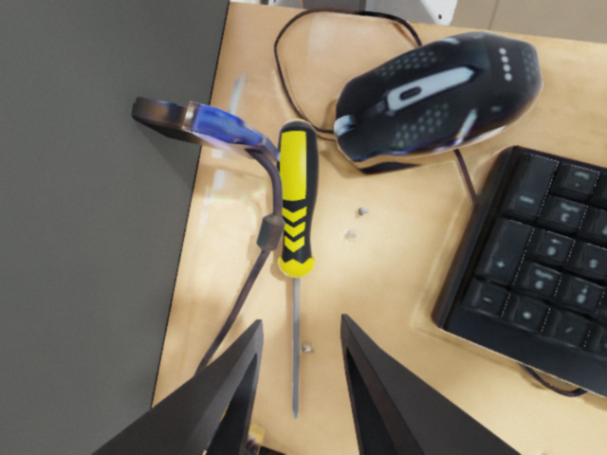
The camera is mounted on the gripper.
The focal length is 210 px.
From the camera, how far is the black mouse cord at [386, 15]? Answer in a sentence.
It's roughly 14.6 centimeters from the lens.
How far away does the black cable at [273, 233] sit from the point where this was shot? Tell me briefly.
Estimated at 12.1 centimeters.
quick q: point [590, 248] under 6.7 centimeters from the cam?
No.
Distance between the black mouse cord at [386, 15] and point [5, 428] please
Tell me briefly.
About 31.1 centimeters, straight-line.
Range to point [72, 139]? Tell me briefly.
Around 9.3 centimeters.
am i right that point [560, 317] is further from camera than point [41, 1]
Yes.
